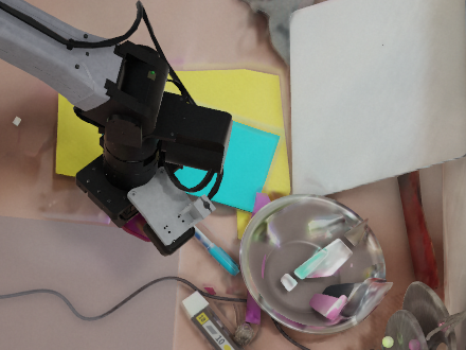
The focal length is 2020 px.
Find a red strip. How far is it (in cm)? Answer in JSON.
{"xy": [414, 220], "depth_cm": 237.8}
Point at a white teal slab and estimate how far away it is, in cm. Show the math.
Location: (323, 258)
Opposite edges: (303, 279), (347, 246)
Span in the image = sqrt((347 - 303)^2 + (279 - 246)^2) = 55 px
Physical span: about 6.6 cm
Distance from the camera = focal length * physical span / span in the image = 2020 * 6.6 / 55 = 242.4 cm
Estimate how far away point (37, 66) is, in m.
1.928
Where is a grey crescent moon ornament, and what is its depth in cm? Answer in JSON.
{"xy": [424, 305], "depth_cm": 214.0}
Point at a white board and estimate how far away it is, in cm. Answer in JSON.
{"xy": [366, 128], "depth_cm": 231.0}
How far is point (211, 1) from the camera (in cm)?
244.3
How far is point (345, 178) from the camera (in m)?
2.315
